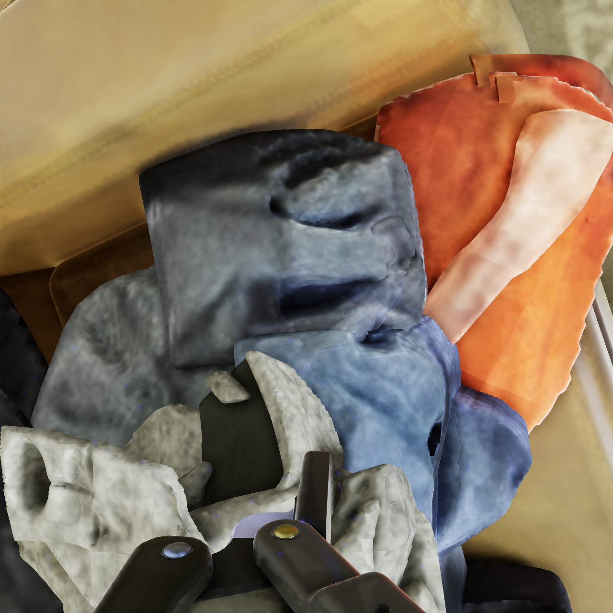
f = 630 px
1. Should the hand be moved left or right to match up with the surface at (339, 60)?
Left.
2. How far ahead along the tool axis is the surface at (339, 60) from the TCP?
~26.0 centimeters.
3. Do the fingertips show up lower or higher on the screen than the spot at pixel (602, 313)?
Lower.
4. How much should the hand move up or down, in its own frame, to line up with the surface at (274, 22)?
Up by 15.7 centimeters.
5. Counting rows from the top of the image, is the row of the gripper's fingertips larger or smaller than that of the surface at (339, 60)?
Larger.
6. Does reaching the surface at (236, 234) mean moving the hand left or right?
Left.
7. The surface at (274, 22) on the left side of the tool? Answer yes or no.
Yes.
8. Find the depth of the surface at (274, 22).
~32.5 centimeters.
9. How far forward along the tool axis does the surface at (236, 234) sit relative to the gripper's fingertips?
~25.0 centimeters.
